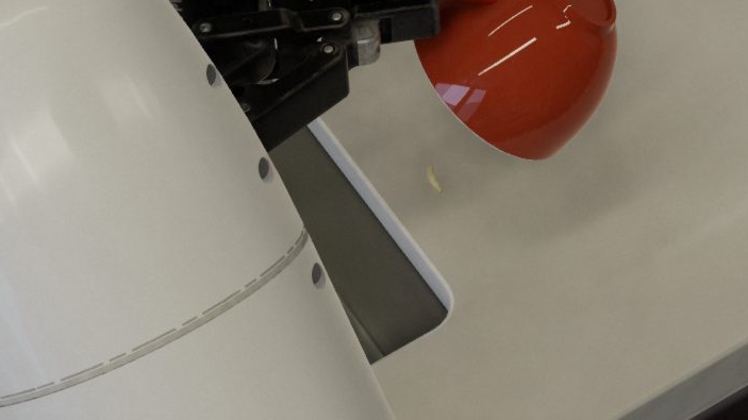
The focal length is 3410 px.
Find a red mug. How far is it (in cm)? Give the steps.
Location: (517, 16)
Edge pixels: (434, 89), (615, 10)
Span in pixels = sqrt((615 - 434)**2 + (89 - 10)**2) = 197 px
Actual span ~ 8.9 cm
Depth = focal length * actual span / span in pixels = 3410 * 8.9 / 197 = 154.1 cm
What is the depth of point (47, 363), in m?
0.91
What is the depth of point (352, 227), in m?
1.66
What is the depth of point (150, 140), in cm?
91.5
